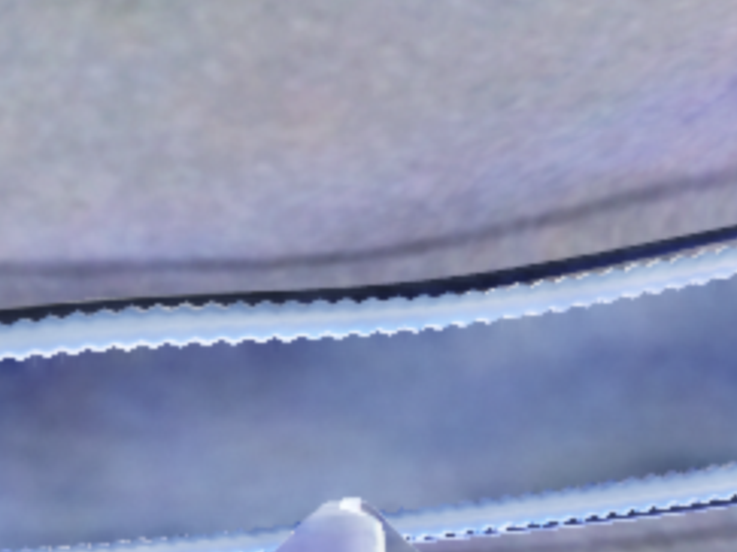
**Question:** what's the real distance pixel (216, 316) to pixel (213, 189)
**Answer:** Roughly 0.01 m

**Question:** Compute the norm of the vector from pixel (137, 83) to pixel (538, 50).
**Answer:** Roughly 0.03 m

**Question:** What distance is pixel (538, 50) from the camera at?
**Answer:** Roughly 0.13 m

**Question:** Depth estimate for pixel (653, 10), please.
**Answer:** Roughly 0.13 m

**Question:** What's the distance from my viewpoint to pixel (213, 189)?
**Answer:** Roughly 0.13 m

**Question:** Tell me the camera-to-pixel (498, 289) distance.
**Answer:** Roughly 0.13 m

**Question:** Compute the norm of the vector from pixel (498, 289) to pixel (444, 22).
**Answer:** Roughly 0.02 m

